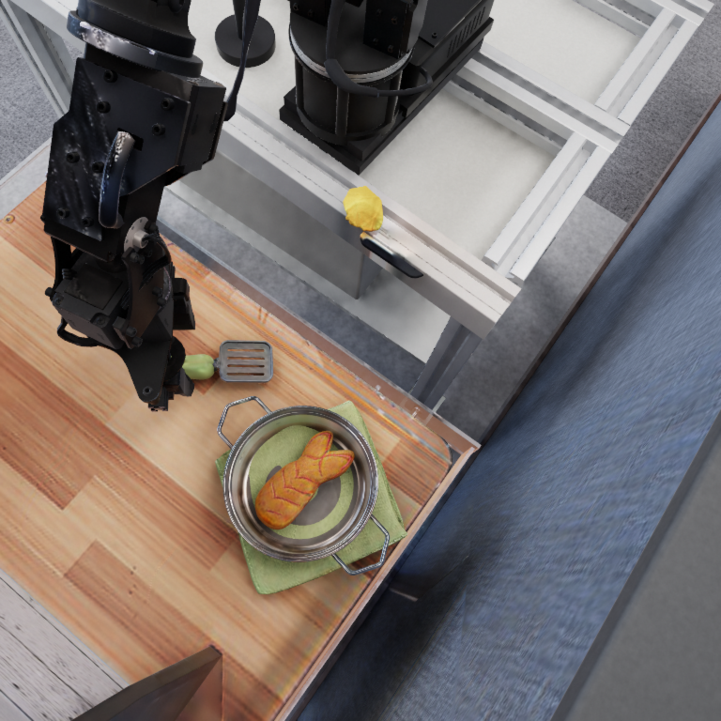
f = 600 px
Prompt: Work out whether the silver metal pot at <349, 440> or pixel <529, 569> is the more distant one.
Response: The silver metal pot at <349, 440>.

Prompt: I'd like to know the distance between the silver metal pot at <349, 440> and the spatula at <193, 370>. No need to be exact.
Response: Around 12 centimeters.

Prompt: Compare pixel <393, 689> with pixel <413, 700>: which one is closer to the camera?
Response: Pixel <413, 700>.

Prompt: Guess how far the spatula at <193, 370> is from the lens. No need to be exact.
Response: Around 43 centimeters.

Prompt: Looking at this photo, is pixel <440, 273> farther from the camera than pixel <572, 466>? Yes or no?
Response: Yes.

